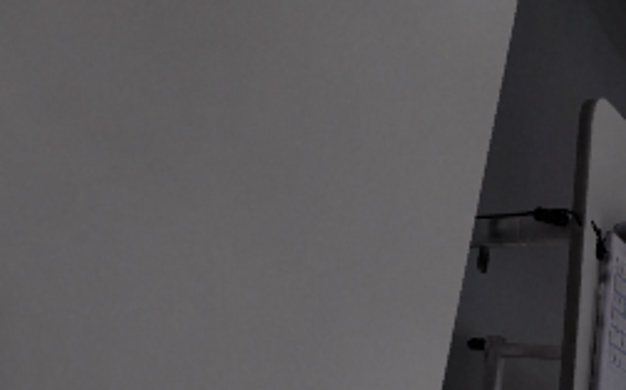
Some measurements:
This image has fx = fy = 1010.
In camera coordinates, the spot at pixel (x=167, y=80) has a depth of 380mm.
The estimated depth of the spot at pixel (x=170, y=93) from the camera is 381mm.
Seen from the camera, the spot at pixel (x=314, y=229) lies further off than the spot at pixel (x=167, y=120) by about 75mm.
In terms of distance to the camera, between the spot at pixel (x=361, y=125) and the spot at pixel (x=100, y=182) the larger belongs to the spot at pixel (x=361, y=125).
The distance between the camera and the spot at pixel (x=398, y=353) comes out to 511mm.
